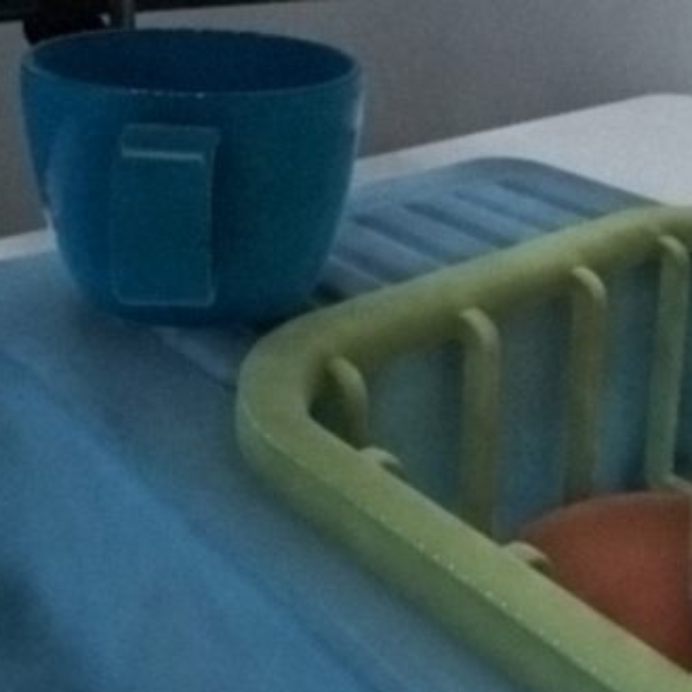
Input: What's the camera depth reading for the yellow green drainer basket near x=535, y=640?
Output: 4.1 inches
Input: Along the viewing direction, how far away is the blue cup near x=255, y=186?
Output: 6.1 inches
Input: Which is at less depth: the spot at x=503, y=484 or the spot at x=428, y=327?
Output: the spot at x=428, y=327
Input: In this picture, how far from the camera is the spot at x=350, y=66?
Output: 6.9 inches
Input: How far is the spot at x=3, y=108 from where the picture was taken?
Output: 74.5 inches
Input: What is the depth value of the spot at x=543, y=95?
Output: 39.3 inches
